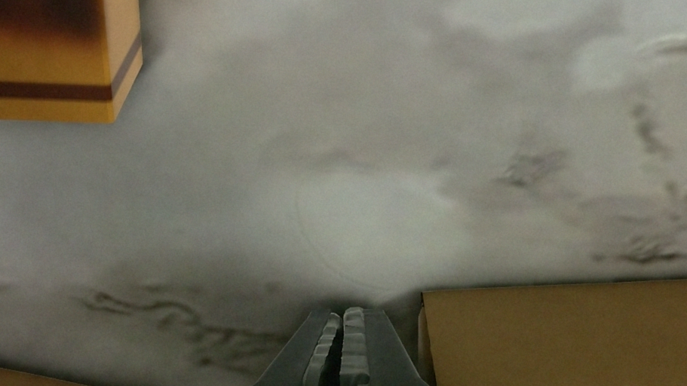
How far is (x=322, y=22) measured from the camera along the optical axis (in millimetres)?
121

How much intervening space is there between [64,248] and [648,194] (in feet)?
0.328

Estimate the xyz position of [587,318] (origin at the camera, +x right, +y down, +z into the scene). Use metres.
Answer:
(0.041, 0.021, 0.138)

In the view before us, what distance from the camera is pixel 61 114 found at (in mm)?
106

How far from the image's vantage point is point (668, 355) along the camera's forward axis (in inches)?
5.08

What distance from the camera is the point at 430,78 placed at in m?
0.126

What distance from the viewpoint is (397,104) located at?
12.9 cm

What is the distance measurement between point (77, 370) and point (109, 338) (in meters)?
0.011

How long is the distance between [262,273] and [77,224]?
3.3 centimetres

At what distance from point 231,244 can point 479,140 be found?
0.046m

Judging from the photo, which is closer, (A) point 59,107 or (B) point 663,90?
(A) point 59,107

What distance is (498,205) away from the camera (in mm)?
139

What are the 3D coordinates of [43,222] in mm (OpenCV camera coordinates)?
(-51, 5, 140)

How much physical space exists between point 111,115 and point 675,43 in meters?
0.083

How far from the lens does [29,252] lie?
143mm

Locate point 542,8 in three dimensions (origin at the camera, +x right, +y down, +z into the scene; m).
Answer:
(0.029, -0.027, 0.121)

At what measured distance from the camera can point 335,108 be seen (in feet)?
0.423

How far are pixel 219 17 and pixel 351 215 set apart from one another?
4.0cm

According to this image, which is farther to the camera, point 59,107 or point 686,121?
point 686,121

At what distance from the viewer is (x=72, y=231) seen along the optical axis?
141mm
